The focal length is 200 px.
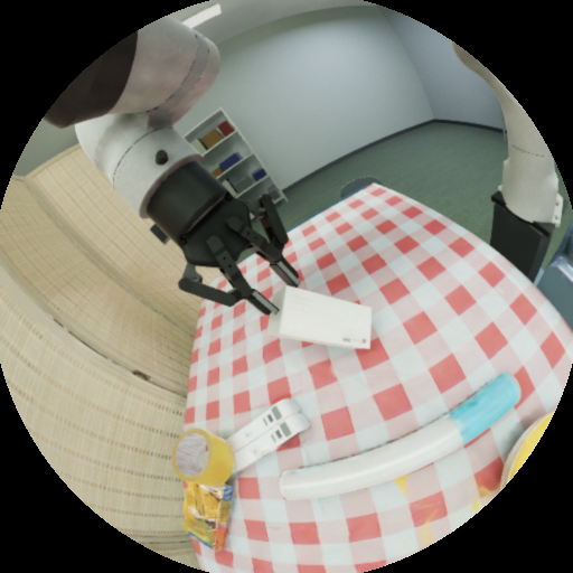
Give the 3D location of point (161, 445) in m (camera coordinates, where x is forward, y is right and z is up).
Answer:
(0.314, -0.296, -0.378)

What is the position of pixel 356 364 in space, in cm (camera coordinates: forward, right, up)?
(26.6, 10.0, -11.1)

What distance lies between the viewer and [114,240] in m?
0.644

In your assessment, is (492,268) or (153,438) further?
(153,438)

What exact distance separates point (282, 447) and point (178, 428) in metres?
0.325

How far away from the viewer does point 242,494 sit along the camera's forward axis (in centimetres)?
19.5

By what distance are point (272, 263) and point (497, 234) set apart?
538 millimetres

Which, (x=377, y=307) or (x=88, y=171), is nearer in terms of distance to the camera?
(x=377, y=307)

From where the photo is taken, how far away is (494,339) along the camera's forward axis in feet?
0.532

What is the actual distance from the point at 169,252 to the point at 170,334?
1.423 ft

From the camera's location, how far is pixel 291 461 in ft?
0.690

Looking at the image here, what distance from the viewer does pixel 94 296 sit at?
412mm

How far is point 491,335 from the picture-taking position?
0.549ft

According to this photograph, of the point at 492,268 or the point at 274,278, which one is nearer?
the point at 492,268

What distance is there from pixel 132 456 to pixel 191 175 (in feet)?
1.782

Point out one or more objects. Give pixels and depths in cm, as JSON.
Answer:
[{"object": "white box", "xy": [321, 321], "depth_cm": 22.7}, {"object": "white elongated block", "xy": [251, 449], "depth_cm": 23.4}, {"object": "white blue roll", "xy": [388, 457], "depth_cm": 13.5}]

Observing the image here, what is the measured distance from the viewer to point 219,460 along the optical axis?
0.203 meters

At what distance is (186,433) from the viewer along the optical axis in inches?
9.54
